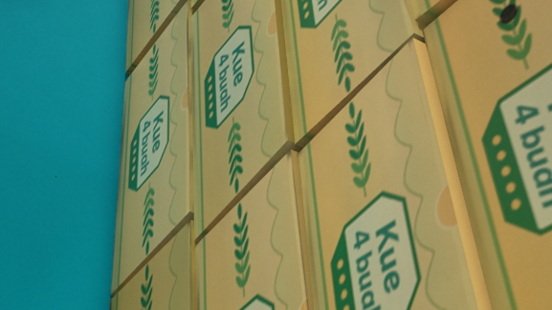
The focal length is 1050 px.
Hey, which is nearer the camera, the spot at pixel (297, 132) or the spot at pixel (457, 127)?
(A) the spot at pixel (297, 132)
(B) the spot at pixel (457, 127)

B

Hey, which is nearer the camera, the spot at pixel (399, 261) or the spot at pixel (368, 63)?
(A) the spot at pixel (399, 261)
(B) the spot at pixel (368, 63)

A

Hey, which is nearer the camera, the spot at pixel (92, 125) or the spot at pixel (256, 115)?
(A) the spot at pixel (92, 125)
(B) the spot at pixel (256, 115)

B

Tell me the distance from the camera to the spot at pixel (184, 148).
(A) 466 millimetres
(B) 264 millimetres
(C) 823 millimetres
(D) 1451 millimetres

A

What's the 3D distance the spot at pixel (399, 261) to the spot at pixel (256, 115)?
(A) 217 millimetres
(B) 125 millimetres
(C) 72 millimetres

B

Find the distance between the spot at pixel (457, 127) and the spot at pixel (297, 132).
(A) 86 millimetres
(B) 182 millimetres

A

